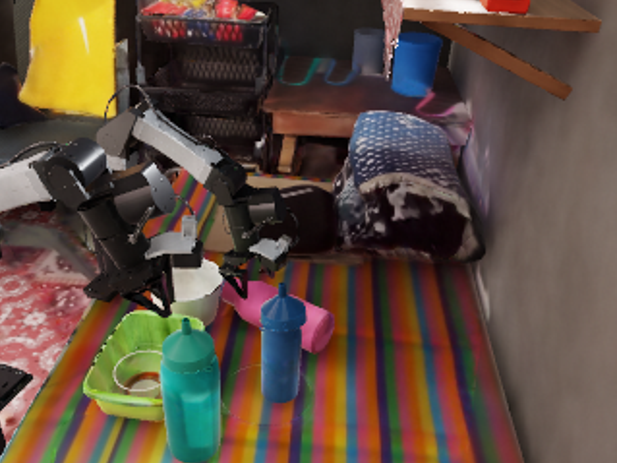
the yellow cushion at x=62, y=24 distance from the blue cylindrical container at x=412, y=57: 1.1 meters
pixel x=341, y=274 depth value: 1.6 meters
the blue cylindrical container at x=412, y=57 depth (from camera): 2.0 meters
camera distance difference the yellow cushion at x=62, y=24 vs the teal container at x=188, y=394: 1.0 meters
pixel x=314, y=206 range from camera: 1.7 meters
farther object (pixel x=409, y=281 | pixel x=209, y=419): pixel x=409, y=281
